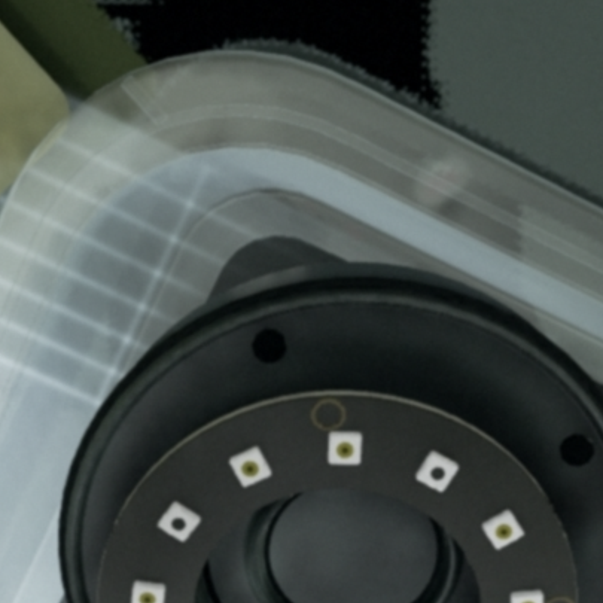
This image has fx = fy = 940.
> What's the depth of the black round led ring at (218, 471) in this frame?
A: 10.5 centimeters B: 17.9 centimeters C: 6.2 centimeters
A: 10.5 centimeters
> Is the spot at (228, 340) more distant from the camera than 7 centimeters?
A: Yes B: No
A: Yes
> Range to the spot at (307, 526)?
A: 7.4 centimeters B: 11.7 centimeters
B: 11.7 centimeters
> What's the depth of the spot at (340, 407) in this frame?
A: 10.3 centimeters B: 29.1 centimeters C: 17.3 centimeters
A: 10.3 centimeters
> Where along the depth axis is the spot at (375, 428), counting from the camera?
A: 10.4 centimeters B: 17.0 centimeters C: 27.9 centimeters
A: 10.4 centimeters
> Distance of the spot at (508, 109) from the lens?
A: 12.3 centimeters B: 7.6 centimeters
A: 12.3 centimeters
